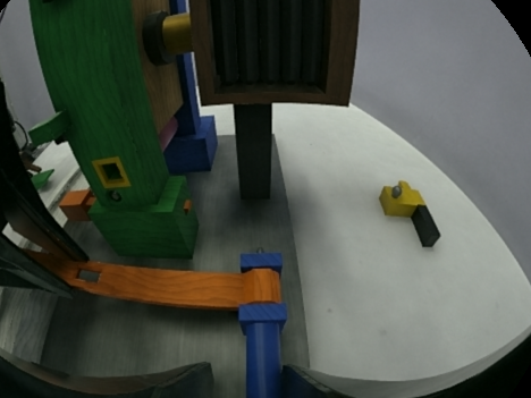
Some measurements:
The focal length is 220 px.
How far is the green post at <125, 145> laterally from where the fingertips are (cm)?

left by 5.5 cm

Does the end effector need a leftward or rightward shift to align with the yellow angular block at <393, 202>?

right

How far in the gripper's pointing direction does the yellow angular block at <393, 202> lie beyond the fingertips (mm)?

93 mm

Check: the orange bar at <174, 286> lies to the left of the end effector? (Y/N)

Y

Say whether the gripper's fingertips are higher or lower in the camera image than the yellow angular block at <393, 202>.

lower

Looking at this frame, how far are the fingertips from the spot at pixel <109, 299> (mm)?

99 mm

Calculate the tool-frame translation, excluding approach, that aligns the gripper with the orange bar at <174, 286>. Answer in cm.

left by 3.6 cm / up by 2.3 cm

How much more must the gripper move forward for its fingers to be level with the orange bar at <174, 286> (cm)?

2.6 cm

